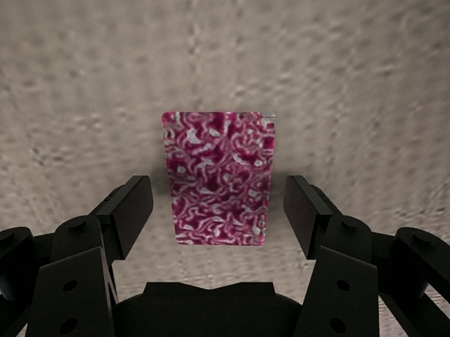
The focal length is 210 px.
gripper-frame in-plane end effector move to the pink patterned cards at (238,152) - 11mm to the right; 20mm up
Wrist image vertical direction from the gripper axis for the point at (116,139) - up
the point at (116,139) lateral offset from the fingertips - 54mm to the left
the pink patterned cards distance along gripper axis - 6mm
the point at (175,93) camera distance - 102mm
